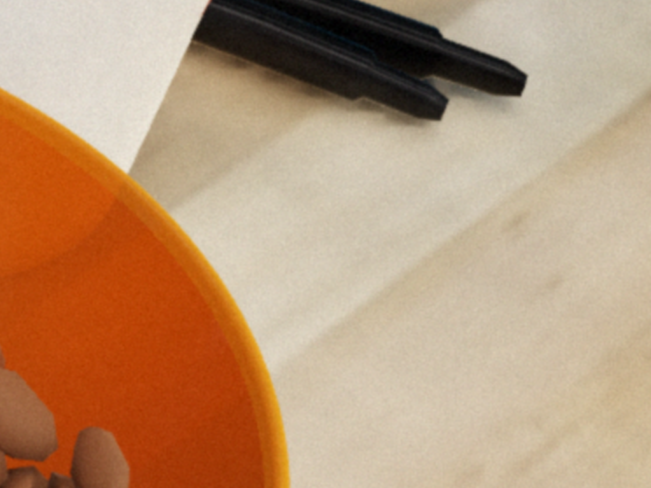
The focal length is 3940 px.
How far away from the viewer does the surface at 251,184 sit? 0.514 m.
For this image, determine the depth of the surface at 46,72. 0.459 m.
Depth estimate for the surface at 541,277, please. 0.516 m.
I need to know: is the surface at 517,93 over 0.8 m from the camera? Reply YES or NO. NO.
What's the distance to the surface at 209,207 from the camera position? 0.509 m.
